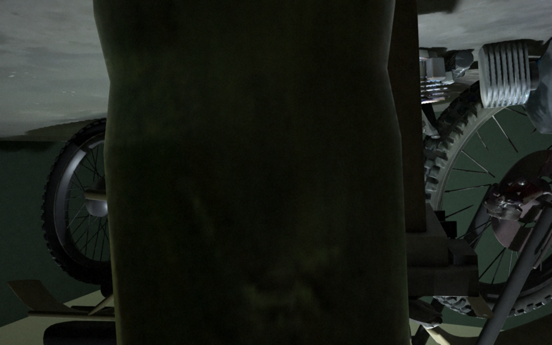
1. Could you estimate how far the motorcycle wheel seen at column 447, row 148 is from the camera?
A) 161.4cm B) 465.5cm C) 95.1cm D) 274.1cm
C
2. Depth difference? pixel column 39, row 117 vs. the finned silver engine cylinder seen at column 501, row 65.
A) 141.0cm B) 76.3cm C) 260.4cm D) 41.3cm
B
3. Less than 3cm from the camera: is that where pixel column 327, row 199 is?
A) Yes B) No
B
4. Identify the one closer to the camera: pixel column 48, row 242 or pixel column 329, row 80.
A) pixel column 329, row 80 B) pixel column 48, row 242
A
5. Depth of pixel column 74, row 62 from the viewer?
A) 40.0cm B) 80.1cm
B
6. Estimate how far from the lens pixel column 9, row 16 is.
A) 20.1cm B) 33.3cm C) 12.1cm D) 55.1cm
D
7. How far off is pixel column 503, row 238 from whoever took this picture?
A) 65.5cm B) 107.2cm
B
